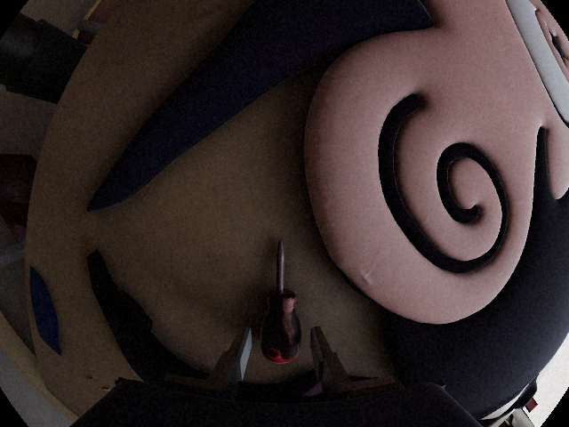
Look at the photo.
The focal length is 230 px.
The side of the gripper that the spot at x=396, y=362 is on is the right.
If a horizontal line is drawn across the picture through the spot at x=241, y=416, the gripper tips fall above it.
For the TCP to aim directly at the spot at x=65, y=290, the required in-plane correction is 26.5 cm to the left and 0.4 cm up.
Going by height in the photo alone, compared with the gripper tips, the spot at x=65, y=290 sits higher.
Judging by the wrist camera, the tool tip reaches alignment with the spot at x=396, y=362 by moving down.
